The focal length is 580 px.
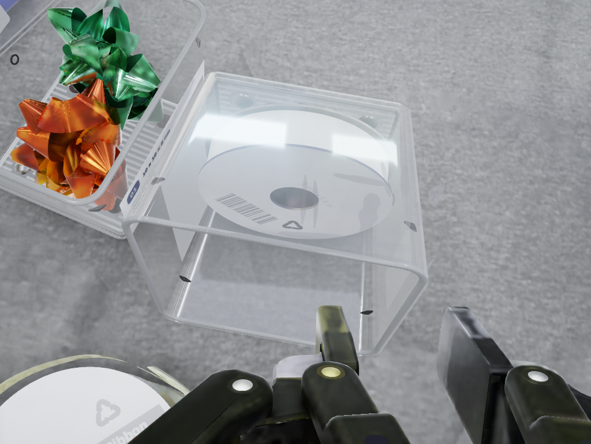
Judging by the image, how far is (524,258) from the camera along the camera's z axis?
0.937ft

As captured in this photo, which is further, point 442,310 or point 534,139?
point 534,139

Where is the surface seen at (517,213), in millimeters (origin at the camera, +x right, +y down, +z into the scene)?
(113, -5, 294)

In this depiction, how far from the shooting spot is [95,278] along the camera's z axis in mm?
274

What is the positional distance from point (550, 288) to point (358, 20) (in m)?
0.180

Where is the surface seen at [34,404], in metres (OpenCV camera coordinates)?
(-0.097, 0.068, 0.215)

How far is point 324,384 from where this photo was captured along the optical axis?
0.115 meters

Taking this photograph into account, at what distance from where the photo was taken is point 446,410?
0.259m

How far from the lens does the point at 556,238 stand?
29.0 centimetres

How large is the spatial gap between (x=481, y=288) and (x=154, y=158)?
0.542 ft

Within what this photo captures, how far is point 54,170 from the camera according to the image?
269 millimetres

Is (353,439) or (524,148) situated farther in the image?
(524,148)

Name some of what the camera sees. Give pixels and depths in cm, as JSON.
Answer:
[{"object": "clear bin", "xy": [241, 248], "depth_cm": 27.9}, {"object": "green bow", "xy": [98, 48], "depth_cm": 25.0}]

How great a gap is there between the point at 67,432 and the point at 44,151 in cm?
11.8

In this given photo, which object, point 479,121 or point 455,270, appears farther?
point 479,121

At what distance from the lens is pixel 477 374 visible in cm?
13.7

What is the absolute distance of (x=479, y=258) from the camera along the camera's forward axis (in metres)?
0.285
